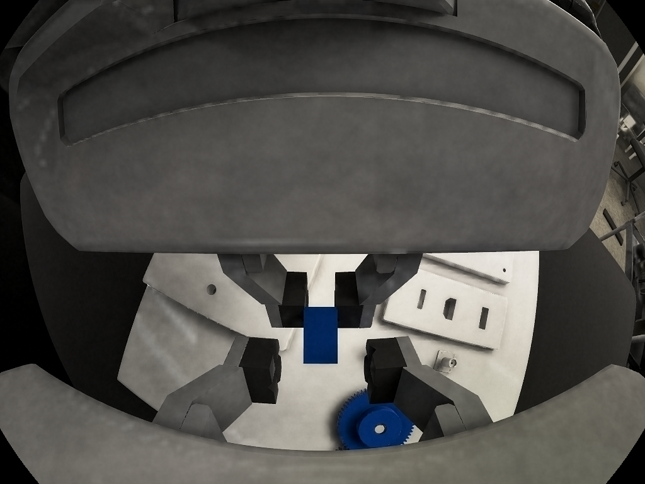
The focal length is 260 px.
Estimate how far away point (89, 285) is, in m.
0.216
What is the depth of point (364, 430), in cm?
15.1
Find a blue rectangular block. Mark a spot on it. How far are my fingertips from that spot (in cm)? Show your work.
Where the fingertips would meet: at (322, 351), depth ≈ 8.7 cm
Blue rectangular block: at (323, 350), depth ≈ 8.5 cm
Forward = object depth - fingertip depth = 8.5 - 8.7 = -0.2 cm
Right of the fingertips ≈ 0.0 cm
Down from the fingertips ≈ -0.1 cm
Distance = √(forward² + right² + down²) = √((-0.2)² + 0.0² + (-0.1)²) = 0.2 cm
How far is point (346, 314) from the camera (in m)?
0.092
